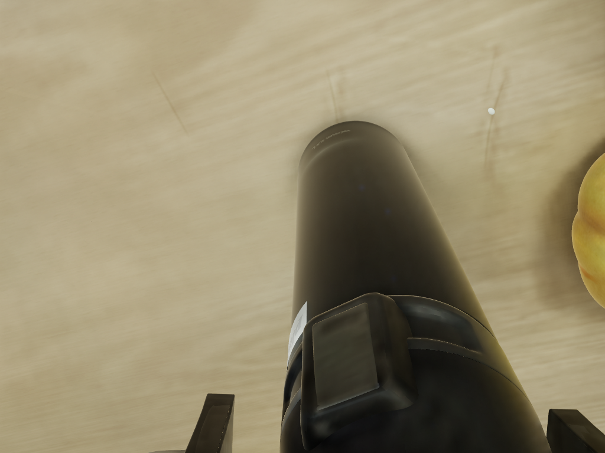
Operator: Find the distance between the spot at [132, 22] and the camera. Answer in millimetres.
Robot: Somewhere near 278 mm.
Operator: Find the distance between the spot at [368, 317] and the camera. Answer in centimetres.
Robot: It's 13 cm away.
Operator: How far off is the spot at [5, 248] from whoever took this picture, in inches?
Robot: Somewhere near 13 in.
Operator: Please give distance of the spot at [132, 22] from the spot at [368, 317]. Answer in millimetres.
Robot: Looks like 224 mm.
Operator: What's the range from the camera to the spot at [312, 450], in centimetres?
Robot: Maybe 11 cm.
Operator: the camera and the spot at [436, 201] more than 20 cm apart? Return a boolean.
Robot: true
